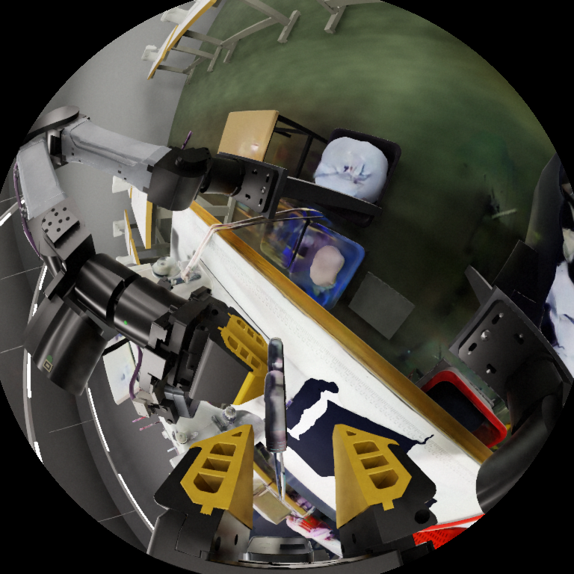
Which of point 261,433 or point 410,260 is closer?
point 261,433

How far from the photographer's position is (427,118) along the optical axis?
57.6cm

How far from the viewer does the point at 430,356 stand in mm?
834

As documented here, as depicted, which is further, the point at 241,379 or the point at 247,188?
the point at 247,188

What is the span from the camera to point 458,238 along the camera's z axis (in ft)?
2.173

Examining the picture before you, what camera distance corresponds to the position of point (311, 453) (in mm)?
383

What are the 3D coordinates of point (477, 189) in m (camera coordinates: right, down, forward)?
(0.802, -0.410, 0.539)

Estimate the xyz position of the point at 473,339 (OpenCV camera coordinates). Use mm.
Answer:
(173, 49, 133)

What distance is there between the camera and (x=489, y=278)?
1.929 ft

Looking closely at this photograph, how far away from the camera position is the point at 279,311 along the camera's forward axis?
350 millimetres

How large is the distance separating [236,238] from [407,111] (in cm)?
103.1

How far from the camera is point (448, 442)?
17.0cm

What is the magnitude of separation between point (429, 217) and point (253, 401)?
38.64 inches

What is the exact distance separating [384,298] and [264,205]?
31.67 inches

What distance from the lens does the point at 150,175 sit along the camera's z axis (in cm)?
20.6

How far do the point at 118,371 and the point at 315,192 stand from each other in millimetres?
637

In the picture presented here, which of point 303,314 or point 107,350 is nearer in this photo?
point 107,350
